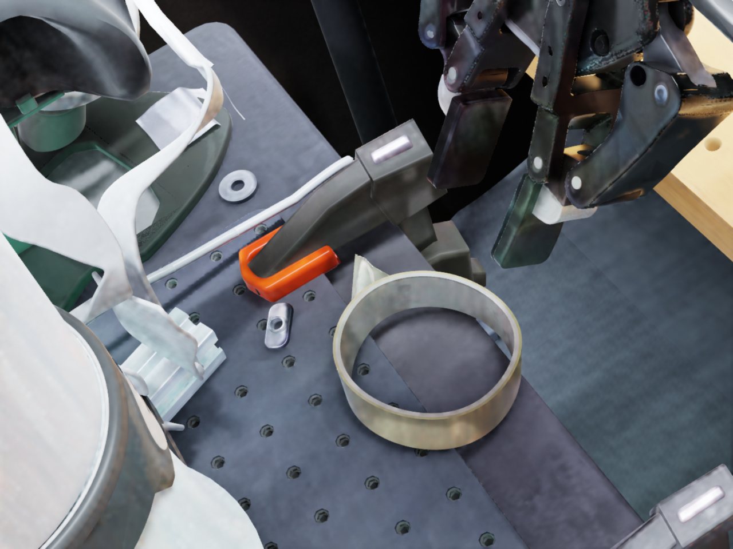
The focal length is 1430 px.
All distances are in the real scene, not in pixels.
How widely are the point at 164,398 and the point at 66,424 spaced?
225 mm

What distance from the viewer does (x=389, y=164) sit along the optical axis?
664mm

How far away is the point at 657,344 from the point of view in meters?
1.599

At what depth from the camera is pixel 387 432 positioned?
1.984 feet

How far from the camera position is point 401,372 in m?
0.649

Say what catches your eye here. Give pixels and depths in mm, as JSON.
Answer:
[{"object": "washer", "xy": [246, 175], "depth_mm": 734}, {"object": "white vr headset", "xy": [82, 241], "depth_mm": 541}, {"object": "rail nut", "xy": [278, 313], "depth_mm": 665}, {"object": "tape roll", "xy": [462, 428], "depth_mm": 599}]

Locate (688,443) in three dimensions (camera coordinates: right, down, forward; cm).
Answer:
(34.2, 18.0, 152.2)

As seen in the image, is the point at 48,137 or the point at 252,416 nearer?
the point at 252,416

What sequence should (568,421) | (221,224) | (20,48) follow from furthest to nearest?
(568,421) → (221,224) → (20,48)

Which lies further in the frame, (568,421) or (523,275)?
(523,275)

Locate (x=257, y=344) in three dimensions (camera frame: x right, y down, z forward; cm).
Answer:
(-5.0, 3.2, 66.1)

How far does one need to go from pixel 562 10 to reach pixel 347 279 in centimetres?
27.2

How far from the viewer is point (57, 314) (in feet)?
1.399

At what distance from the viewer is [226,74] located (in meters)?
0.783

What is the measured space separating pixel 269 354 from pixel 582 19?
271mm

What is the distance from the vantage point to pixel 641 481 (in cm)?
151.0

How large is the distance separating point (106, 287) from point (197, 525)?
0.331 ft

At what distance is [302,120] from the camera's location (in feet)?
2.464
